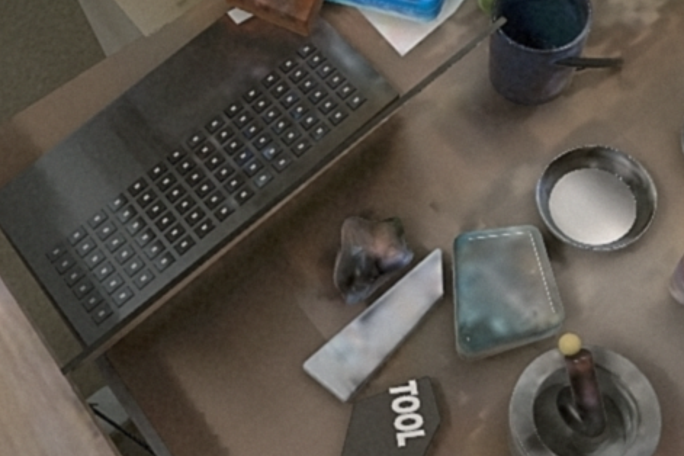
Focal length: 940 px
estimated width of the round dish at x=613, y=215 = 9.9 cm
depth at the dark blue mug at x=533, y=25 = 86.0 cm
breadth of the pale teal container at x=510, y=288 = 8.0 cm
